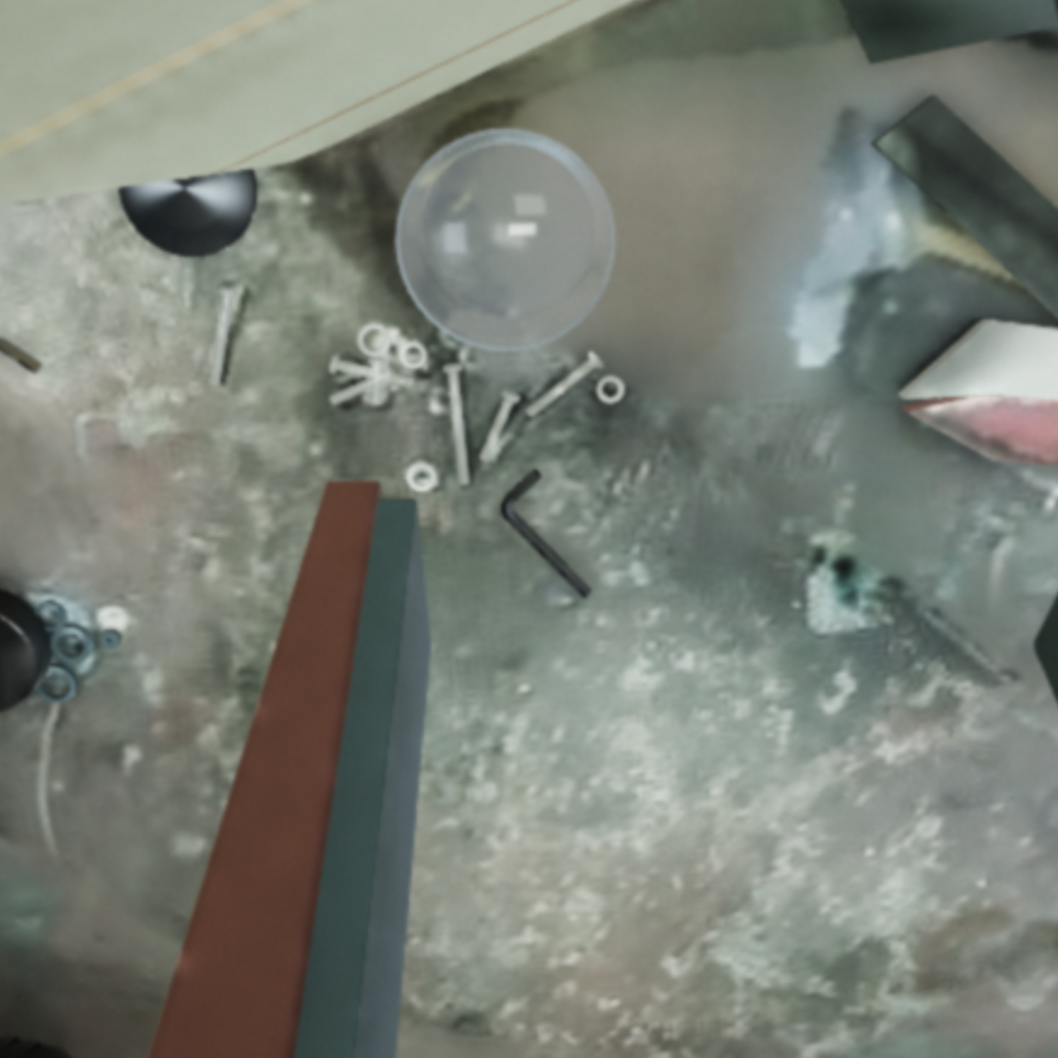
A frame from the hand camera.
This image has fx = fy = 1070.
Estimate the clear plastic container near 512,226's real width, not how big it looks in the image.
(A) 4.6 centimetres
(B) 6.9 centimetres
B
